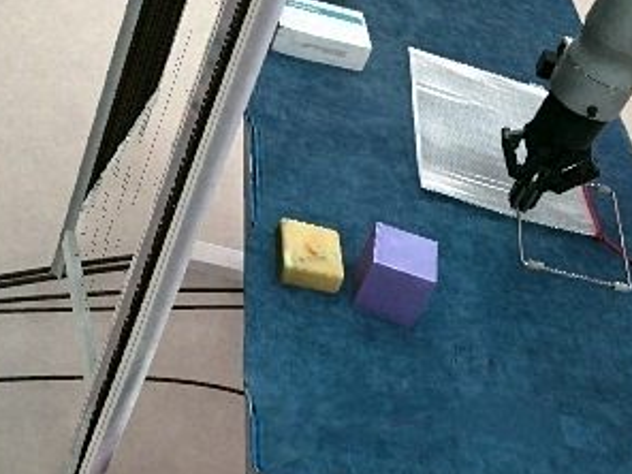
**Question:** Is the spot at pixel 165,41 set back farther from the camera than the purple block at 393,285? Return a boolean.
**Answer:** True

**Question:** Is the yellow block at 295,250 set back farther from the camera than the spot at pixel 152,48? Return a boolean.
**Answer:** False

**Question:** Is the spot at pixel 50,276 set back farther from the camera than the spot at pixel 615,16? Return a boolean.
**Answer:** True

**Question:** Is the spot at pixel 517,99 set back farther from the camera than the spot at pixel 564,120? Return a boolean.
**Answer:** True

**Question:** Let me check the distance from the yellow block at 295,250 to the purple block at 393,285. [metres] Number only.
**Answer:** 0.11

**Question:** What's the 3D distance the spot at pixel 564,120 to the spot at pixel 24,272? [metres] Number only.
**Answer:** 1.16

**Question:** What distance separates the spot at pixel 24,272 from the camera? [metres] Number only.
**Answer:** 2.14

